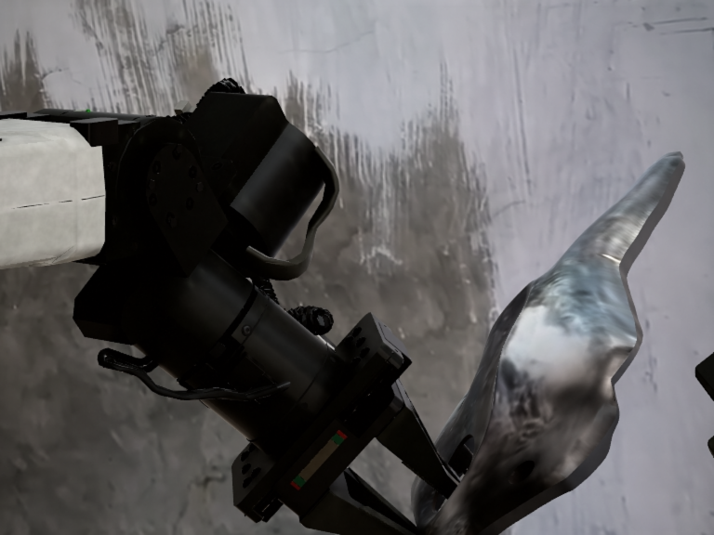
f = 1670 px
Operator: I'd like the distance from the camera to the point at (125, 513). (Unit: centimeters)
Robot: 121.5 cm
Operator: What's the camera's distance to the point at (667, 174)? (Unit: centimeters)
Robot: 96.6 cm
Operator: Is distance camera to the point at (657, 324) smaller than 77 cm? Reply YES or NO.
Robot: NO
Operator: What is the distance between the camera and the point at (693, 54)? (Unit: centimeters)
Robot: 110.0 cm
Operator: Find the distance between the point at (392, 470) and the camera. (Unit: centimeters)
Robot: 119.0 cm
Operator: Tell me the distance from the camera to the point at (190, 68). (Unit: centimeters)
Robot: 113.4 cm
